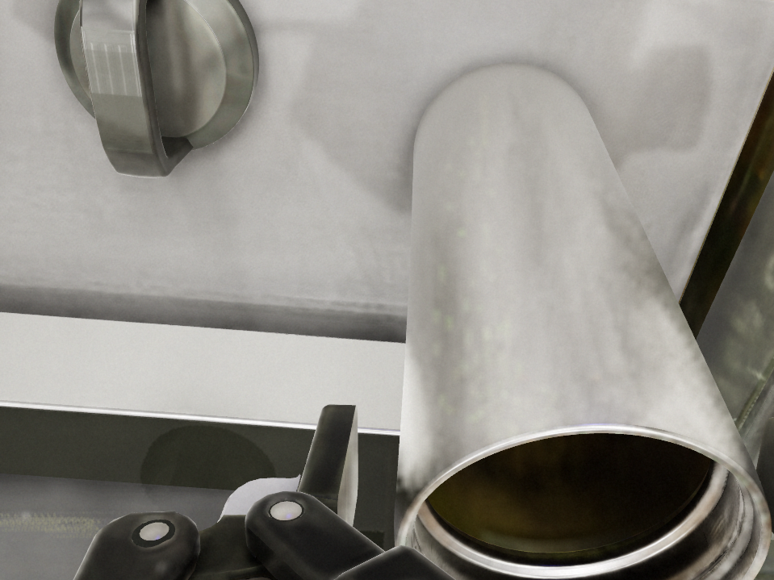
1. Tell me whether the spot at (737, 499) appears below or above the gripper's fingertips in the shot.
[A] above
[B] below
[B] below
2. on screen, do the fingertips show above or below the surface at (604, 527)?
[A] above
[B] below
[A] above
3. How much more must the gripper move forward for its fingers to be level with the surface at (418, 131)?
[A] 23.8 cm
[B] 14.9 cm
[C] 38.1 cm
[B] 14.9 cm
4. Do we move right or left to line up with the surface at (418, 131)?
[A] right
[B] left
[B] left
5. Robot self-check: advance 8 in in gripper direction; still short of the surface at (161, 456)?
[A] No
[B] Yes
[A] No
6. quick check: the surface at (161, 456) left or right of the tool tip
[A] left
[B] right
[A] left
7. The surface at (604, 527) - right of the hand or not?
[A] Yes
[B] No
[A] Yes
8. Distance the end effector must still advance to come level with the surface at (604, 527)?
1.1 cm
